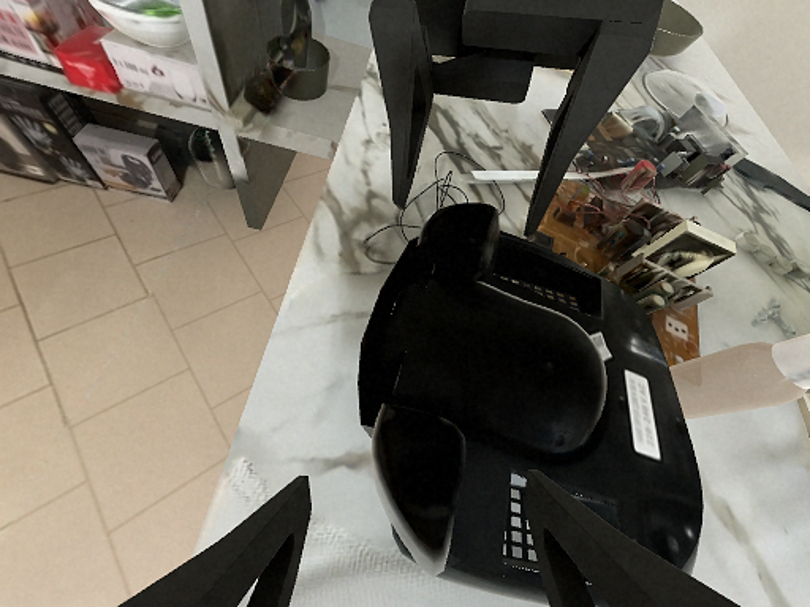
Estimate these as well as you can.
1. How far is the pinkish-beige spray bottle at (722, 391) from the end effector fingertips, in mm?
The pinkish-beige spray bottle at (722, 391) is 176 millimeters away.
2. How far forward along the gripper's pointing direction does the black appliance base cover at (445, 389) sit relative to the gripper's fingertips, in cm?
3.8 centimeters in the pointing direction.
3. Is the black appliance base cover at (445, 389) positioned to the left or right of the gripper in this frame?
Right, no doubt.
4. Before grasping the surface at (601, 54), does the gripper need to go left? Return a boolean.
False
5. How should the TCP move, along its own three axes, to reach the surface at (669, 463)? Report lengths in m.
The fingertips will meet the surface at (669, 463) after a gripper-frame move of 0.125 meters right, 0.036 meters down and 0.055 meters forward.
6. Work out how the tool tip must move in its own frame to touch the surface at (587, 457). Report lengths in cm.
Measured from the fingertips in the gripper frame, the surface at (587, 457) lies 7.8 centimeters right, 2.4 centimeters down and 4.3 centimeters forward.
